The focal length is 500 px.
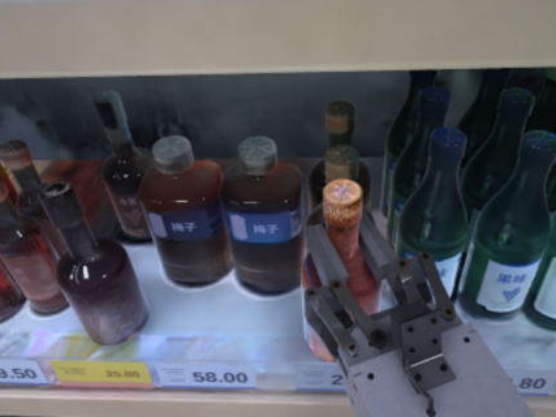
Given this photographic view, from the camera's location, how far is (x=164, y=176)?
516 millimetres

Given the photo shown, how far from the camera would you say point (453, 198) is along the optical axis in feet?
1.402

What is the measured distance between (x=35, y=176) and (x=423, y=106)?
39.9 centimetres

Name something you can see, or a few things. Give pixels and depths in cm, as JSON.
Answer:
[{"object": "dark round bottle", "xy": [85, 283], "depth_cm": 46.4}]

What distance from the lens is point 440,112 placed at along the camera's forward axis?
0.451 meters

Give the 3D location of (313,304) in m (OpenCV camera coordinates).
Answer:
(0.025, 0.067, 0.349)

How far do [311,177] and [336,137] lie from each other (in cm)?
6.2

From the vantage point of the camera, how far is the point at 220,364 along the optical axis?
1.504ft

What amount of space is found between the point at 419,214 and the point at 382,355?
163 mm

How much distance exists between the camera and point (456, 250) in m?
0.453

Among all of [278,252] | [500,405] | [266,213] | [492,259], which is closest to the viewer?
[500,405]

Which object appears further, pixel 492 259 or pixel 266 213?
pixel 266 213

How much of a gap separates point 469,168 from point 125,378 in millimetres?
395

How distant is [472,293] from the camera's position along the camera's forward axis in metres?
0.496

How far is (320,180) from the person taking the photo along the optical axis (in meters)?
0.536

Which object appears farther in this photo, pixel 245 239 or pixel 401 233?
pixel 245 239

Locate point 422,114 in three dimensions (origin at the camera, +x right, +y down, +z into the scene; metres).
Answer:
(0.134, -0.088, 0.458)

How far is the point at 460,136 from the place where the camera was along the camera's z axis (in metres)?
0.400
